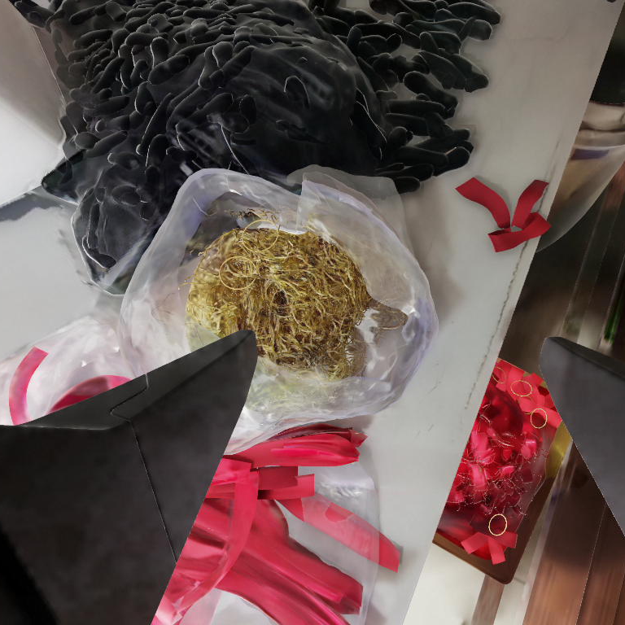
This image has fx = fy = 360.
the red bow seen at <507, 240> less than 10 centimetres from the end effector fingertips no
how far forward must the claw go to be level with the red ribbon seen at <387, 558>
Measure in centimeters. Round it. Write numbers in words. nine centimetres
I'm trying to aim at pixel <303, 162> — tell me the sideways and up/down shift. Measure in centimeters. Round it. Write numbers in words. left seven centimetres, up four centimetres
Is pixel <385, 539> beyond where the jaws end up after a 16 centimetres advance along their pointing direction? no
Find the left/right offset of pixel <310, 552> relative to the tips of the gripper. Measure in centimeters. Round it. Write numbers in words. left six centimetres
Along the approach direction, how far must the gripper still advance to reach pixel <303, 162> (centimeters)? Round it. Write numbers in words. twenty-five centimetres
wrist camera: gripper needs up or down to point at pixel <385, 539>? down
